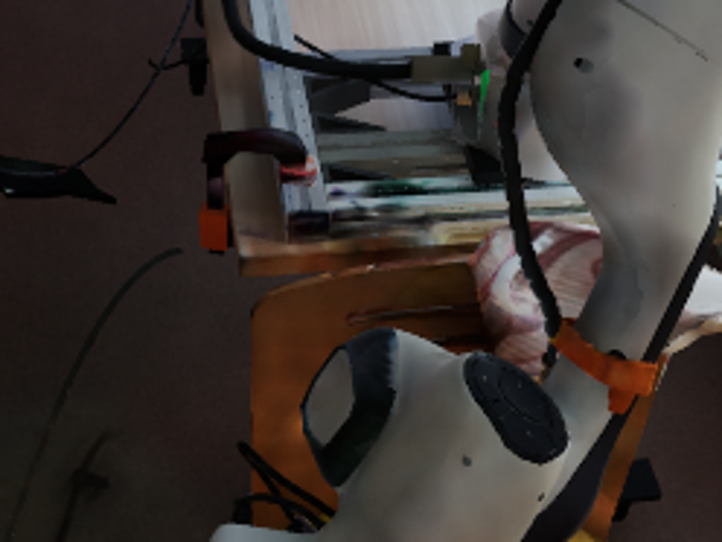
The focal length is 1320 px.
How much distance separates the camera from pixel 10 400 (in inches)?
78.15

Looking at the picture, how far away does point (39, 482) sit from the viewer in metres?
1.891

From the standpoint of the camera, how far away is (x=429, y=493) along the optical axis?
2.100 ft

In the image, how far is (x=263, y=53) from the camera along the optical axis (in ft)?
4.410

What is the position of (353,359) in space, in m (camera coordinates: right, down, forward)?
(-0.004, 0.049, 0.722)

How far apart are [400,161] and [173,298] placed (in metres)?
0.946

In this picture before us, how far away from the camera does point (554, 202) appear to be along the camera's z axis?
4.133ft

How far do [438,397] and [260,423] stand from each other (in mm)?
591

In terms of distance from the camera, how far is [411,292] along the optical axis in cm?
119.3

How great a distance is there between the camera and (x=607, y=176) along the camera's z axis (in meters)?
0.688

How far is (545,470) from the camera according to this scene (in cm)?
64.5

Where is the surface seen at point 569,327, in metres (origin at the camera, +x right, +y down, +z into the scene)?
(0.123, 0.034, 0.777)

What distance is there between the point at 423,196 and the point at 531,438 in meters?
0.621

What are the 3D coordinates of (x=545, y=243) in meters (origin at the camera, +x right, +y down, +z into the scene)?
(0.166, -0.024, 1.175)

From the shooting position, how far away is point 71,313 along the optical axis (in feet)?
6.932
